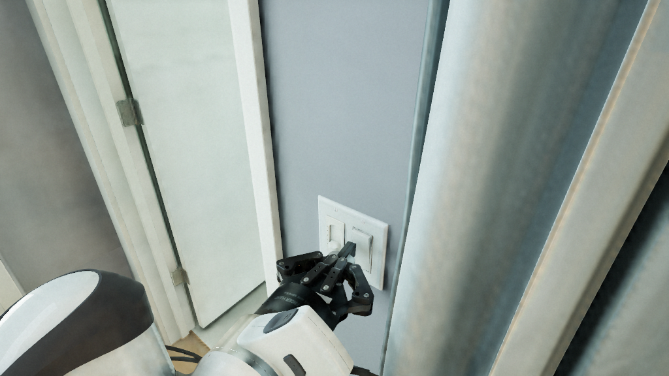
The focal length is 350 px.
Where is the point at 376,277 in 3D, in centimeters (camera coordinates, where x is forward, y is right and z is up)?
(48.6, 5.8, -12.3)

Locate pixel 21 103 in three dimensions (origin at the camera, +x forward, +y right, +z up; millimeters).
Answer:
(1100, -980, 265)

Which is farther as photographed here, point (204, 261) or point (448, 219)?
point (204, 261)

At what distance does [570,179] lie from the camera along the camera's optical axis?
0.625ft

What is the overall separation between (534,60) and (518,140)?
4.3cm

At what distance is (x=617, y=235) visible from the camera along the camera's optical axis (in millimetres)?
181

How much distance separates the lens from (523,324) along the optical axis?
0.208m

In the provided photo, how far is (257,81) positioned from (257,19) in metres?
0.074

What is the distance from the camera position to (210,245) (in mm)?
1593

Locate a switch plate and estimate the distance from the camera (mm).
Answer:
[330,228], 511 mm

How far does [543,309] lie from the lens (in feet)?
0.664

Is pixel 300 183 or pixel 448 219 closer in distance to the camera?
pixel 448 219

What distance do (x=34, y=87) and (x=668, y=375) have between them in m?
1.525

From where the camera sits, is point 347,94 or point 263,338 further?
point 347,94

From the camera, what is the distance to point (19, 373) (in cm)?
19.9

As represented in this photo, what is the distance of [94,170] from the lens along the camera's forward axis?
1.203 meters

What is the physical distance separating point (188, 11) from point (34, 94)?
0.554 m

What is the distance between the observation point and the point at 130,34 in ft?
3.526
